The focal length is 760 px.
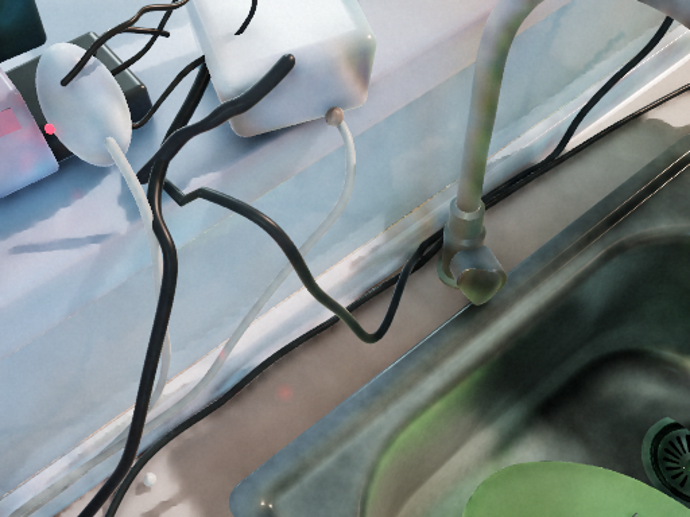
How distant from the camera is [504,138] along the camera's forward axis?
706mm

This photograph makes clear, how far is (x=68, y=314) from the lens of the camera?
414 mm

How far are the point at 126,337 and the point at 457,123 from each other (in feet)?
1.04

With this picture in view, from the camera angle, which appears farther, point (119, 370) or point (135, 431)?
point (119, 370)

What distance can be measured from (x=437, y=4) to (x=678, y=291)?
41.9 cm

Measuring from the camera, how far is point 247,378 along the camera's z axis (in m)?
0.61

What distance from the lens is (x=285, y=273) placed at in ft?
1.47

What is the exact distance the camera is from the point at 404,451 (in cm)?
62.9

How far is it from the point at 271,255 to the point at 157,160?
7.13 inches

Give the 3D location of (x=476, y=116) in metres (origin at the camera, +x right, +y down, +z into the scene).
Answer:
(0.089, -0.096, 0.514)

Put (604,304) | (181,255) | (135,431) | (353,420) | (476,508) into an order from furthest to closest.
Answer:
(604,304)
(476,508)
(353,420)
(181,255)
(135,431)

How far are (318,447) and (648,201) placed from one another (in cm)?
38.8

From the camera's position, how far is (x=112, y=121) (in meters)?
0.39

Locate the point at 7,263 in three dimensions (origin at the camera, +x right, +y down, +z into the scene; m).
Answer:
(-0.174, 0.002, 0.394)

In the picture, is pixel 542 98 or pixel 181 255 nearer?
pixel 181 255

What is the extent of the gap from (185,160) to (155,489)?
0.27 metres

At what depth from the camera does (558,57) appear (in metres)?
0.68

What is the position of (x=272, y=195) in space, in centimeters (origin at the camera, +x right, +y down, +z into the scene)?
(-5.1, -4.4, 53.5)

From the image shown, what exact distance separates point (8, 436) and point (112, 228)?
0.646 ft

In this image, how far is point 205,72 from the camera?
0.43 metres

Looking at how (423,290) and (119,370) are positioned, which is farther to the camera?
(423,290)

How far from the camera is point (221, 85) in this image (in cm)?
40.2

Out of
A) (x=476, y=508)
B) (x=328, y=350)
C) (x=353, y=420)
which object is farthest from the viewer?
(x=476, y=508)
